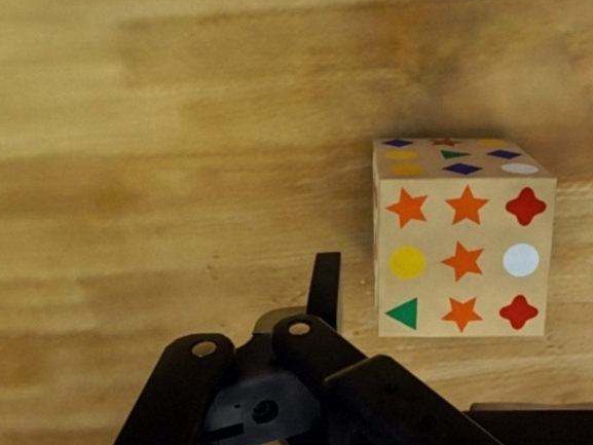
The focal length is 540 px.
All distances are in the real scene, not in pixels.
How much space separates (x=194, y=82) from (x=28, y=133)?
7.5cm

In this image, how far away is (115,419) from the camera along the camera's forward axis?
0.286 meters

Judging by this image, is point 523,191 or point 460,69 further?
point 460,69

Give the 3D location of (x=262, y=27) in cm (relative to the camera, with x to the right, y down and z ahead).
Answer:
(-1.3, -7.8, 20.8)

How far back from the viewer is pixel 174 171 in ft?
0.771

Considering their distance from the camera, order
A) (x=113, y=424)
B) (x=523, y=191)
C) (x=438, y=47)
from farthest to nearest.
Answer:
(x=113, y=424) → (x=438, y=47) → (x=523, y=191)

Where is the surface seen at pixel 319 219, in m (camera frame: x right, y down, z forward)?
(0.011, -0.002, 0.236)

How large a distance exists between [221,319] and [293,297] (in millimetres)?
35

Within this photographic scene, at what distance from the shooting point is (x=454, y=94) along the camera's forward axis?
20.9 cm

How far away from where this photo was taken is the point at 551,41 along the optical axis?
197 millimetres

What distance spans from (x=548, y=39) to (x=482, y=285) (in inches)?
4.01

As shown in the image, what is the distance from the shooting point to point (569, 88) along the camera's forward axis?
20.2 cm

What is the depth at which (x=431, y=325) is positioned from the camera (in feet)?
0.603

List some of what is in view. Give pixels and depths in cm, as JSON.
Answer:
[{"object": "multicolour puzzle cube", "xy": [461, 271], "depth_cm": 17.5}]

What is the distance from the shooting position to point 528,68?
20.1cm

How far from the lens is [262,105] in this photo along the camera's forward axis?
22.0 centimetres

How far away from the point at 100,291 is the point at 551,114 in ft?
0.696
